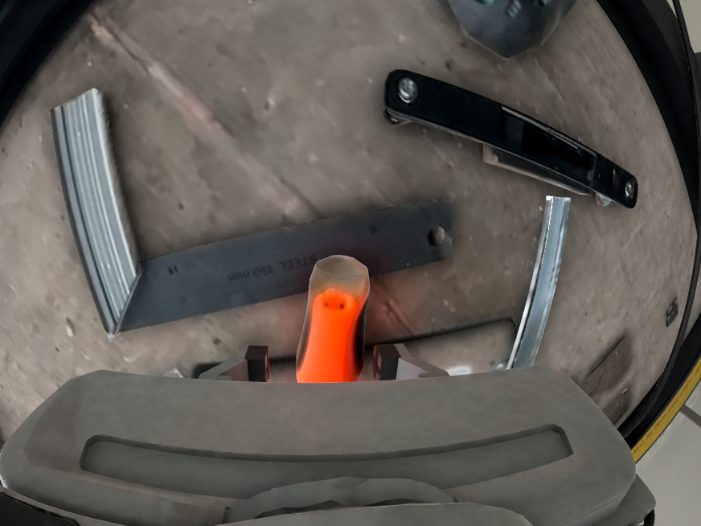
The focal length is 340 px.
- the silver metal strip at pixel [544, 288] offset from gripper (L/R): right by 14 cm
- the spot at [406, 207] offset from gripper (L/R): right by 4 cm
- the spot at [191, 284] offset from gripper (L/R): left by 7 cm
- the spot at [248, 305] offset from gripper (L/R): left by 4 cm
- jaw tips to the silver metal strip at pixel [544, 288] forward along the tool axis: 1 cm
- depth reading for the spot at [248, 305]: 17 cm
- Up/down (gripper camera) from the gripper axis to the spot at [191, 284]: up
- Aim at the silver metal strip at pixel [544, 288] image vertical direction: up
